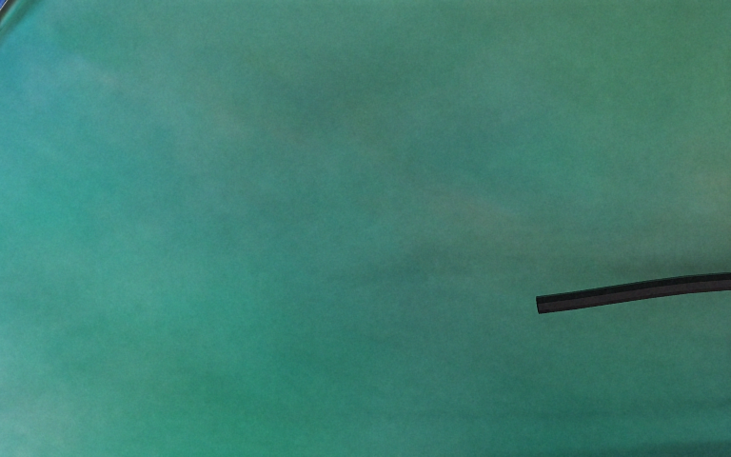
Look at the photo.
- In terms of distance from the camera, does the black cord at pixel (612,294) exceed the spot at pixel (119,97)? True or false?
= false
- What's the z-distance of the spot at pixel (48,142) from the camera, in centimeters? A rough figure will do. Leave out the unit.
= 27
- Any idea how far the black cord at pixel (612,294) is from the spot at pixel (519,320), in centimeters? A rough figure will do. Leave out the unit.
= 7
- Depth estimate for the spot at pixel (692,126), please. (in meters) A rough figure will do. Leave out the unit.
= 0.17
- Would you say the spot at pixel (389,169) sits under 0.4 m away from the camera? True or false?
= true
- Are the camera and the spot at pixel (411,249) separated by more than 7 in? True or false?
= true
